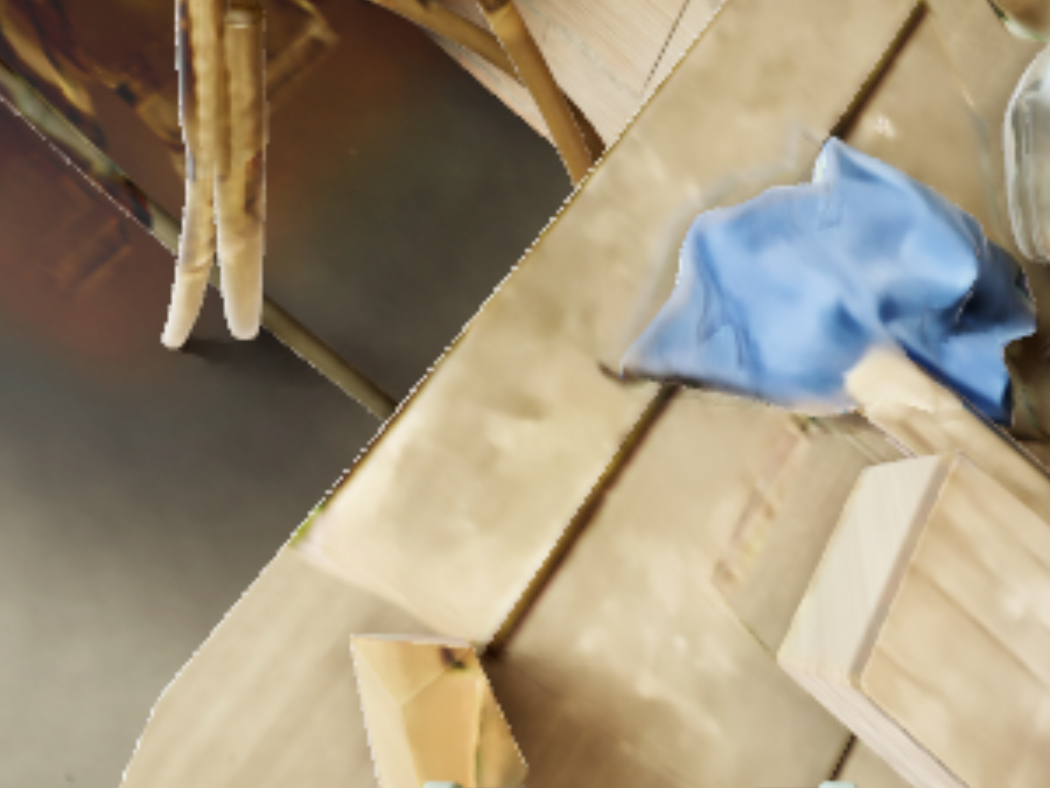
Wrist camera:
How wide does the hand have to open to take the blue cloth at x=876, y=292? ~113 mm
Distance of the blue cloth at x=876, y=292 from the lens? ~236 mm
